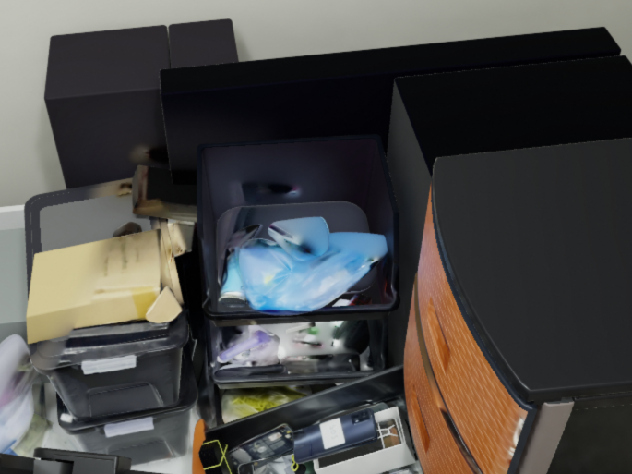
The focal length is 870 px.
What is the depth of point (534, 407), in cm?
104.3
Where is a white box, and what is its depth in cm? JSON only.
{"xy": [365, 464], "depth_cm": 163.0}
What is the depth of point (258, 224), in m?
1.766
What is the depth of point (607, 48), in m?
1.733
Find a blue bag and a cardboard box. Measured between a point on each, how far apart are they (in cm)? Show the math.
Blue bag: pixel (289, 295), depth ≈ 164.6 cm
Cardboard box: pixel (103, 283), depth ≈ 165.5 cm
Difference in the image plane ≈ 35.2 cm
Depth difference = 165.5 - 164.6 = 0.9 cm
Total distance = √(difference in the image plane² + depth difference²) = √(35.2² + 0.9²) = 35.2 cm
